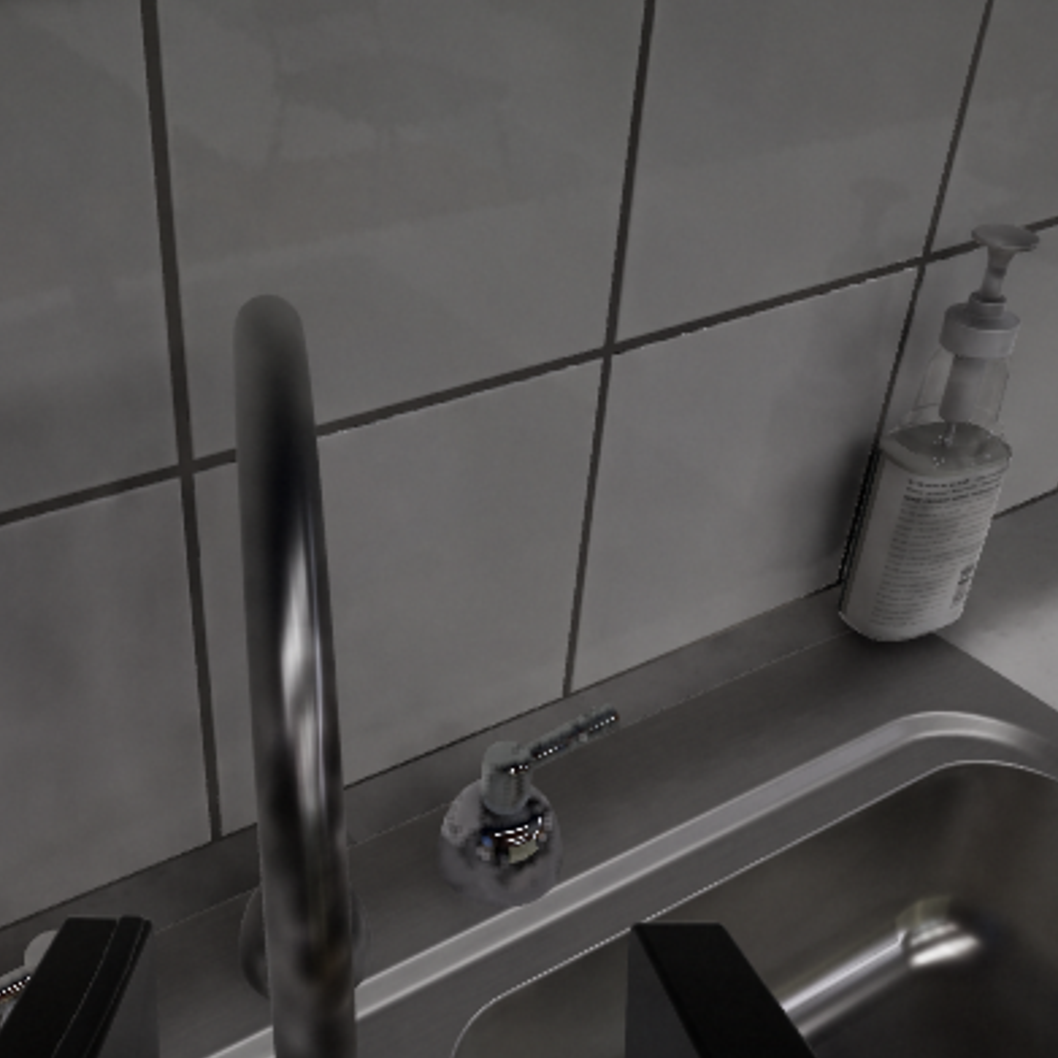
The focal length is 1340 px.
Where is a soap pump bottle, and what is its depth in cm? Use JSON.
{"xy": [926, 534], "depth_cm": 69.5}
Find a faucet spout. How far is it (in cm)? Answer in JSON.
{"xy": [296, 859], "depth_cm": 24.6}
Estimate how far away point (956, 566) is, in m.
0.717
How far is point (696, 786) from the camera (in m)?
0.647
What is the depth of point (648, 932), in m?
0.101
